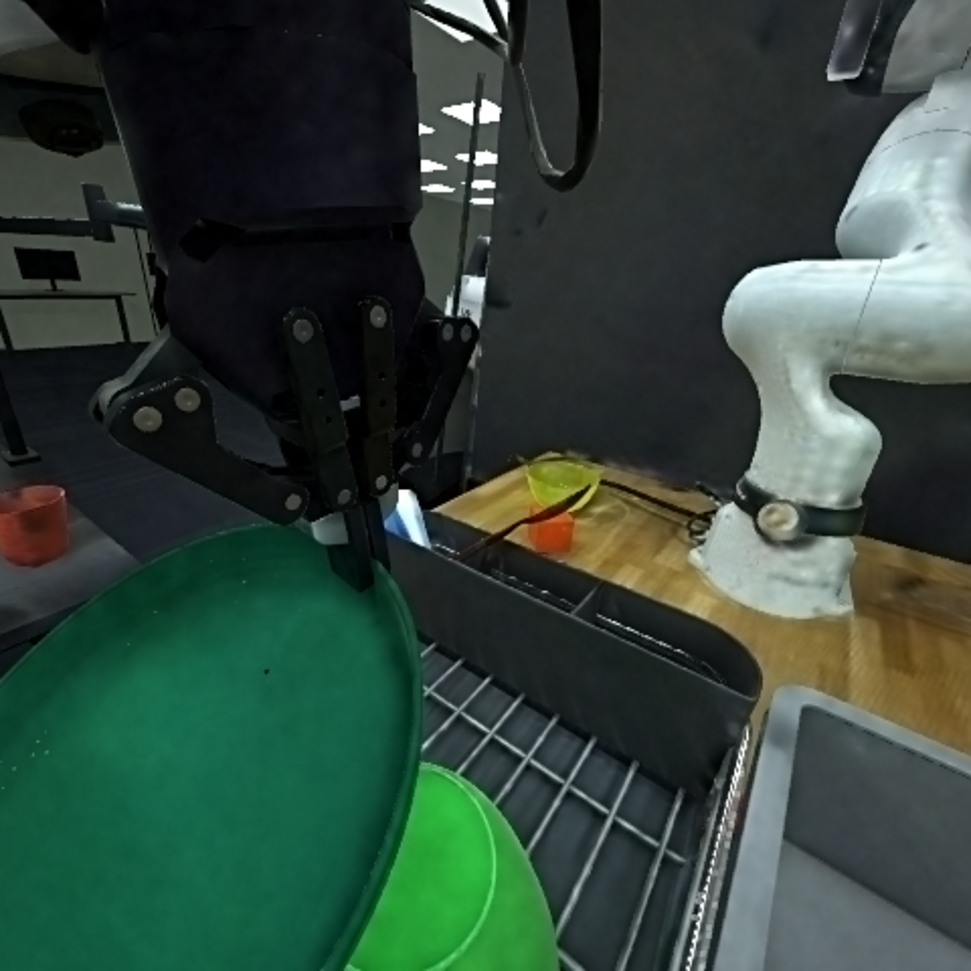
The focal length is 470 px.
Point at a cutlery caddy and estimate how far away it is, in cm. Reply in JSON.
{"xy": [670, 696], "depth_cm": 28.5}
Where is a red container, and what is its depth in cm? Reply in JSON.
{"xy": [7, 518], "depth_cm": 54.2}
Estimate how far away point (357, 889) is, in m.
0.13
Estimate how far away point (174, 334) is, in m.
0.12
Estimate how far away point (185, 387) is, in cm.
11.6
